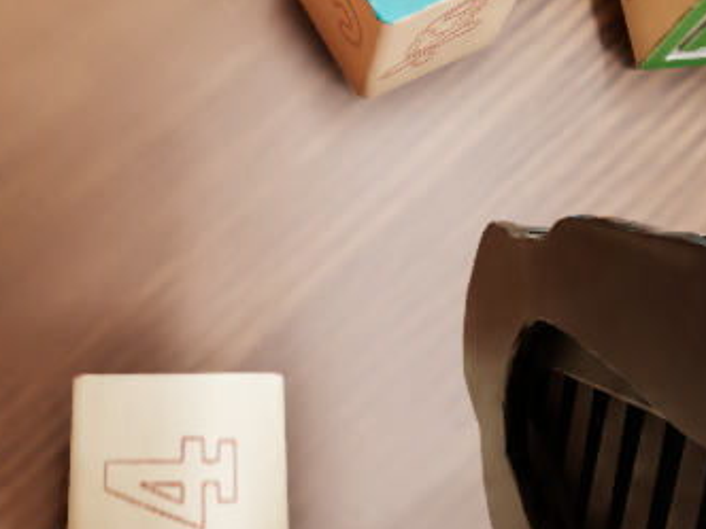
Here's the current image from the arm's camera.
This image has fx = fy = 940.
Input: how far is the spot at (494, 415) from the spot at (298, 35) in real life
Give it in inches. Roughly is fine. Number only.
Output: 5
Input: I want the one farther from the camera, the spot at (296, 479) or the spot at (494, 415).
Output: spot at (296, 479)
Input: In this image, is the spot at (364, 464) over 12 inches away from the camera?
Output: nope
